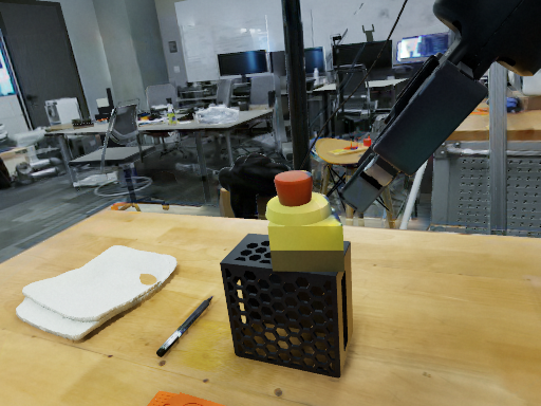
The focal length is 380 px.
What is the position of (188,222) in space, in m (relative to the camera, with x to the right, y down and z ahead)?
(-0.196, 0.047, 0.913)

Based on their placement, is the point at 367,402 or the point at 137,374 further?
the point at 137,374

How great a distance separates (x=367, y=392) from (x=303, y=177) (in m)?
0.242

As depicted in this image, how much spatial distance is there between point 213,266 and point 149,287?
0.122m

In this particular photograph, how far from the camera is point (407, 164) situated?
21.5 centimetres

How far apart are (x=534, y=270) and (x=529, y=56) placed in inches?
19.74

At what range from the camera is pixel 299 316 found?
42.1cm

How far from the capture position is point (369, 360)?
455mm

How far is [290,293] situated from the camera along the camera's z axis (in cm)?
41.5

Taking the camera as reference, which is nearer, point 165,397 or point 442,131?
point 442,131

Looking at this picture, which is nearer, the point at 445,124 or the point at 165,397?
the point at 445,124

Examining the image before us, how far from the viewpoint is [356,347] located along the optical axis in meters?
0.476

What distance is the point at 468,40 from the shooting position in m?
0.210

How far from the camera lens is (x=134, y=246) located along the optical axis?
2.675ft

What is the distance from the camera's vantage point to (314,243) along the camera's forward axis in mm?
384

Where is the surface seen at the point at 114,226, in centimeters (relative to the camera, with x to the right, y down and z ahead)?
(-38.1, 5.8, 93.5)

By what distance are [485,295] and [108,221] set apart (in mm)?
841
